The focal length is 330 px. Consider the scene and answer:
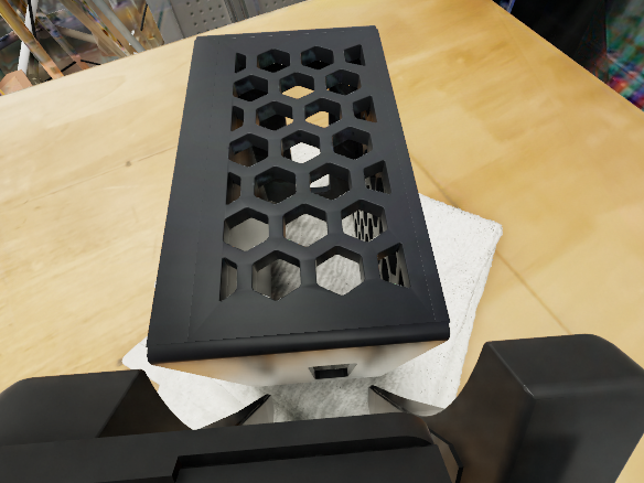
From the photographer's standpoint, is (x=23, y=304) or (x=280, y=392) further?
(x=23, y=304)

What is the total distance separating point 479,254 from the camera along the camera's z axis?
0.23 m

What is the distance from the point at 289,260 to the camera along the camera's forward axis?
0.321 feet

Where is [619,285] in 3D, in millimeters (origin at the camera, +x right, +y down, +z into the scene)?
(214, 31, 235)

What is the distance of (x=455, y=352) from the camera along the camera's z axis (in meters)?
0.21

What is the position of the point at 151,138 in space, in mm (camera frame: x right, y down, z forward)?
(-158, -96, 305)

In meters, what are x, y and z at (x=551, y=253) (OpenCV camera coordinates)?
(0.174, 0.009, 0.247)

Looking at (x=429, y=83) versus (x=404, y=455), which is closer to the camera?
(x=404, y=455)

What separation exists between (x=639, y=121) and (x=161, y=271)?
0.42m

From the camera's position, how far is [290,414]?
0.19m

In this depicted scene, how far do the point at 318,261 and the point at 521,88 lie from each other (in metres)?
0.34

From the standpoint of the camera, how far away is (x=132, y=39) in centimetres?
121.7

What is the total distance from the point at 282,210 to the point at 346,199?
0.02m

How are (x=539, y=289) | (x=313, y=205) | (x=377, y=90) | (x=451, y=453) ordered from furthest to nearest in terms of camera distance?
(x=539, y=289) → (x=377, y=90) → (x=313, y=205) → (x=451, y=453)

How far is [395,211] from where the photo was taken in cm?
10.0

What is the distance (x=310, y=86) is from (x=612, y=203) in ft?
0.91

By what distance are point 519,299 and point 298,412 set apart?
0.557 ft

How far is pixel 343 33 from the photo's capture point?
0.456ft

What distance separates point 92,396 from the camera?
0.04 meters

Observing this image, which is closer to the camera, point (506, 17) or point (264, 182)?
point (264, 182)

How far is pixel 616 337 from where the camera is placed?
0.22 metres

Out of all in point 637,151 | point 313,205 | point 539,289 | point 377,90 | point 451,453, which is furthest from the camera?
point 637,151
